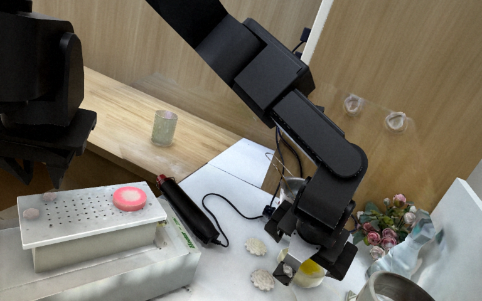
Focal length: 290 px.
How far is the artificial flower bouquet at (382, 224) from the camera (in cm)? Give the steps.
Physical size: about 13.8 cm
Edges: (363, 241), (410, 201)
Size in pixels = sqrt((410 - 363)^2 + (241 - 201)^2) = 62 px
Distance from the camera = focal length * physical size / size in pixels = 290 * 13.8 / 62 = 64.5 cm
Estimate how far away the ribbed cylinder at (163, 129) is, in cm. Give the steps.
Physical size: about 11.2 cm
Edges: (160, 145), (167, 111)
Size in pixels = sqrt((167 - 160)^2 + (145 - 111)^2) = 35 px
Distance from the camera = focal length * physical size / size in pixels = 290 * 11.2 / 35 = 92.8 cm
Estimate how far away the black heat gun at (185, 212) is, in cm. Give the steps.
Physical size: about 4.2 cm
Edges: (180, 217), (196, 204)
Size in pixels = sqrt((196 - 180)^2 + (217 - 204)^2) = 21 px
Distance from the camera = focal length * physical size / size in pixels = 290 * 4.2 / 21 = 58.0 cm
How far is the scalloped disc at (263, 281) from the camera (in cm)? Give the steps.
Physical size: about 4.5 cm
Edges: (253, 272), (272, 289)
Size in pixels = sqrt((272 - 253)^2 + (289 - 272)^2) = 25 px
Distance from the camera = focal length * physical size / size in pixels = 290 * 4.5 / 25 = 52.2 cm
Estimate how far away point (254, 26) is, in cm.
47.3
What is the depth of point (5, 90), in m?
0.196
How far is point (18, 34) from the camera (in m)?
0.190
